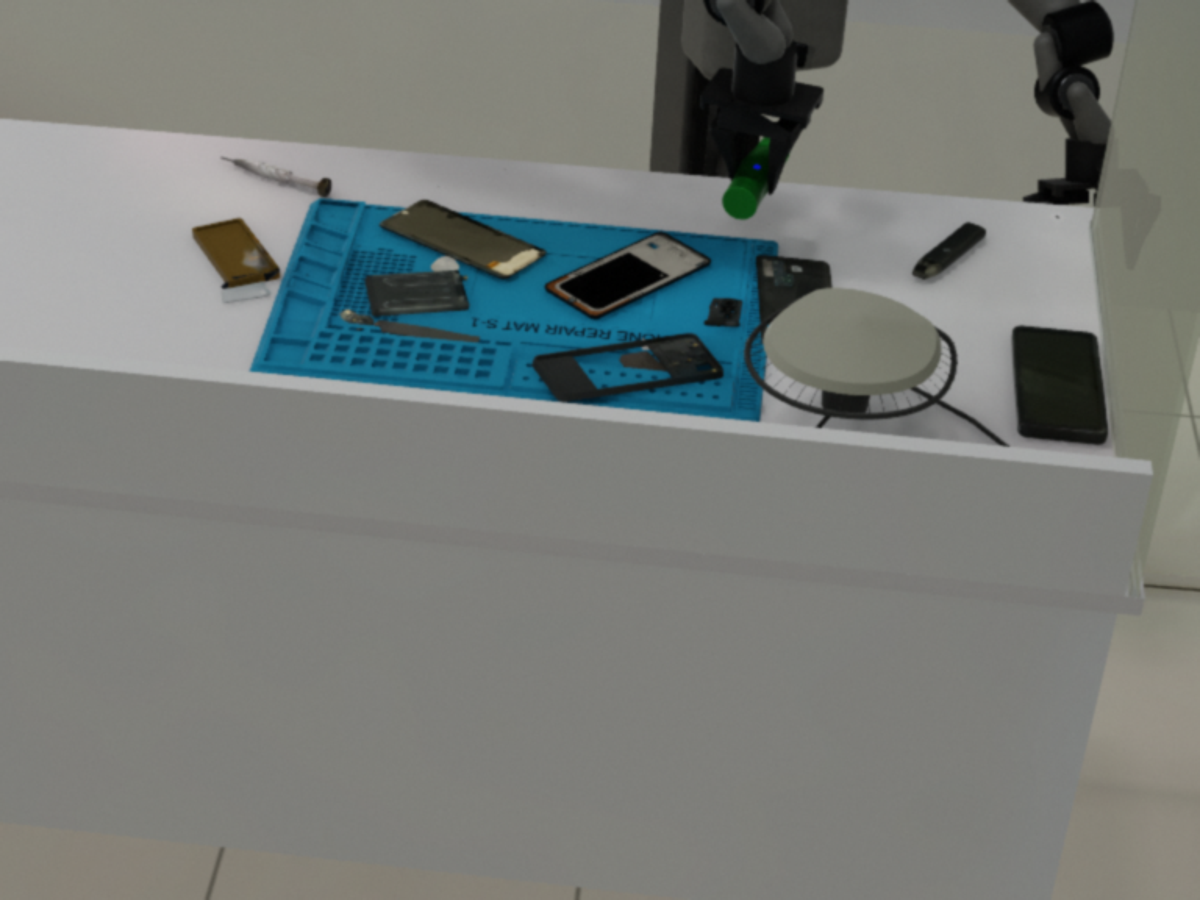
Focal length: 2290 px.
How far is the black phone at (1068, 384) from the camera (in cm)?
213.4
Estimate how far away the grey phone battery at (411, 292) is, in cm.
210.3
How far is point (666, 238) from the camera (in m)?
2.200
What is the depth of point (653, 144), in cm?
278.1
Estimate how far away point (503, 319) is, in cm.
207.9
